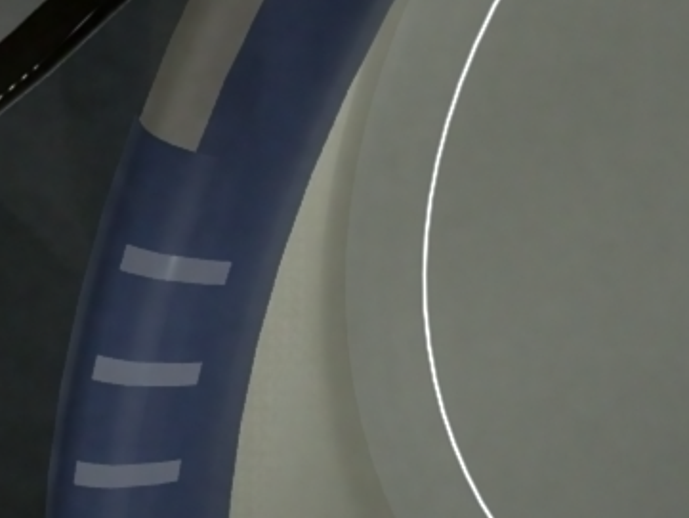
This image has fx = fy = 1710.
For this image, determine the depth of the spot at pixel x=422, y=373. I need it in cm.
32.8 centimeters
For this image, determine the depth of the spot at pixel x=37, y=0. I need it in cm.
17.2 centimeters
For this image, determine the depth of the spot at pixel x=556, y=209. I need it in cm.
31.9 centimeters
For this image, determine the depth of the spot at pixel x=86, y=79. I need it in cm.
29.8 centimeters
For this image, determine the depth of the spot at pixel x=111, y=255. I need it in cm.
17.2 centimeters
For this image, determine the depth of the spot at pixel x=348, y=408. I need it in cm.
31.6 centimeters
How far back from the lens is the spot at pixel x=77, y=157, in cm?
30.3 centimeters
